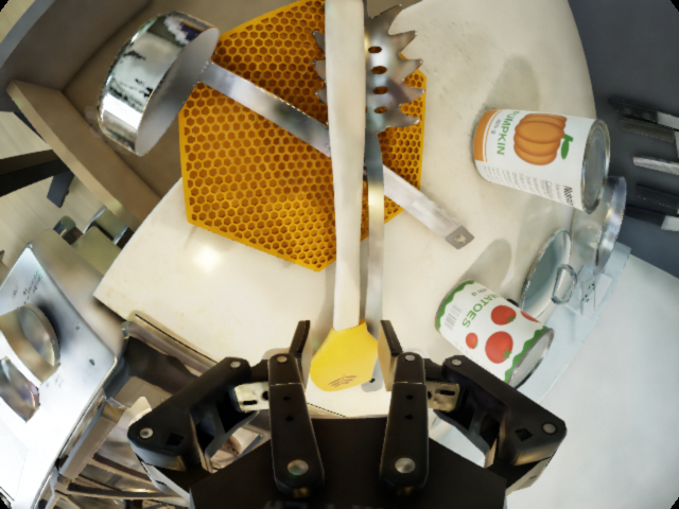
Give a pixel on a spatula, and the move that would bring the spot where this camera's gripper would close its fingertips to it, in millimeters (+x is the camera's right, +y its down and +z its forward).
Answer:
[338, 357], offset (-3, 38, 65)

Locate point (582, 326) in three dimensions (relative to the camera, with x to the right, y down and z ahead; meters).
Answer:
(0.518, 0.152, 0.444)

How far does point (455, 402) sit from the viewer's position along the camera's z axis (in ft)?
0.326

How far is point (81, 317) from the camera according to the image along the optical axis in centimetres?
12.8

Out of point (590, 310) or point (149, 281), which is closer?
point (149, 281)

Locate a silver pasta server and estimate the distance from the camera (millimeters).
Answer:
(373,173), 160 millimeters

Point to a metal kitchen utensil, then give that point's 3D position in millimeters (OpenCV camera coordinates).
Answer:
(137, 120), at (-70, -46, 74)

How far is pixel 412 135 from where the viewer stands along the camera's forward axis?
0.197 m

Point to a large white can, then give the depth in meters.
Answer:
[570, 159], 0.147 meters

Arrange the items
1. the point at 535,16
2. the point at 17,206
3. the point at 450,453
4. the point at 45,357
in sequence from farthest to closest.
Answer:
the point at 17,206
the point at 535,16
the point at 45,357
the point at 450,453

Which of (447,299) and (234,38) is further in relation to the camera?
(447,299)

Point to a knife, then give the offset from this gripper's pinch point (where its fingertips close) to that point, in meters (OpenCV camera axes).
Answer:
(648, 194), offset (0.593, -0.161, 0.157)

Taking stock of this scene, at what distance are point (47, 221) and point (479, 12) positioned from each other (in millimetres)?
1352

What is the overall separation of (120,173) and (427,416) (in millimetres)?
330

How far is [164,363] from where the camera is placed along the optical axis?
165 mm

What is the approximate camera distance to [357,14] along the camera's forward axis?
10.9cm

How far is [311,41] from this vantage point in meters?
0.142

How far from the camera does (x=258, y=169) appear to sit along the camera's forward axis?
162 millimetres

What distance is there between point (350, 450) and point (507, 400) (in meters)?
0.054

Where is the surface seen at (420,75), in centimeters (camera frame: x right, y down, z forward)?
(6.0, -13.3, 17.9)

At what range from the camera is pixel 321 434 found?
0.073 meters

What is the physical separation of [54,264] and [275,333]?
0.179 metres
